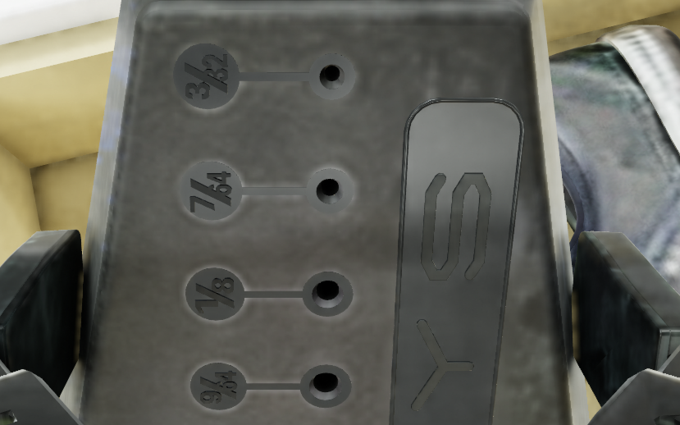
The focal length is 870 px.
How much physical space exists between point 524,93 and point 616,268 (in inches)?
1.25

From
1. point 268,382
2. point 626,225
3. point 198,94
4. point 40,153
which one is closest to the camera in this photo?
point 198,94

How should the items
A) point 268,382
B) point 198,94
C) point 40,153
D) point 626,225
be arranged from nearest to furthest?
1. point 198,94
2. point 268,382
3. point 626,225
4. point 40,153

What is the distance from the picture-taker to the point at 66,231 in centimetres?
13.9

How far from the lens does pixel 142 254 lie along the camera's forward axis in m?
0.123

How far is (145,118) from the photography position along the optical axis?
0.375 ft

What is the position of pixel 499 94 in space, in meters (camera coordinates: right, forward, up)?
(0.021, 0.114, 0.015)

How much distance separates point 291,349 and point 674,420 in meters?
0.064

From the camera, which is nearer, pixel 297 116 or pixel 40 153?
pixel 297 116

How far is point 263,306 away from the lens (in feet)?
0.418

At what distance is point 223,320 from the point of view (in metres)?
0.128

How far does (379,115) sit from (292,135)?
0.039ft

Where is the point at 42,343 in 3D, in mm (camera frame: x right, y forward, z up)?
(-42, 122, -18)

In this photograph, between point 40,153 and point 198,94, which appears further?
point 40,153

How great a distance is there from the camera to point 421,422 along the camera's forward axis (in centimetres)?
13.7

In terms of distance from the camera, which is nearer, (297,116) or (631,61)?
(297,116)

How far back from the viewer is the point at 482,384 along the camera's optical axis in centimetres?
13.4

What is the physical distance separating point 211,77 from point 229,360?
0.044 meters

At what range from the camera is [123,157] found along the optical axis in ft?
0.384

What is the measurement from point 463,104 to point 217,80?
32 mm

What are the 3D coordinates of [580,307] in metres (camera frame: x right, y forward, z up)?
(0.039, 0.142, -0.015)

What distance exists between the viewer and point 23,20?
0.299 metres

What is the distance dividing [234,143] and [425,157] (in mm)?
26
